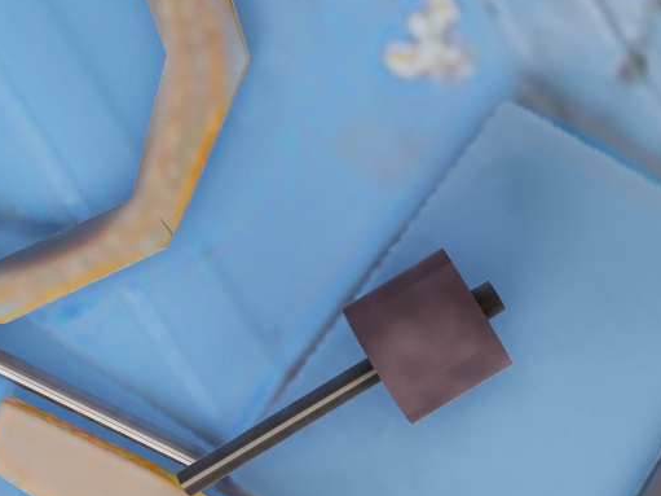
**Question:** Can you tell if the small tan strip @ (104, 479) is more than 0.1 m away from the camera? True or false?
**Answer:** true

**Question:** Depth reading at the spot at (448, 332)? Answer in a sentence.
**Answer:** It's roughly 0.156 m from the lens.

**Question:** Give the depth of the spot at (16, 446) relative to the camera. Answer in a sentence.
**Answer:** The spot at (16, 446) sits about 0.169 m away.

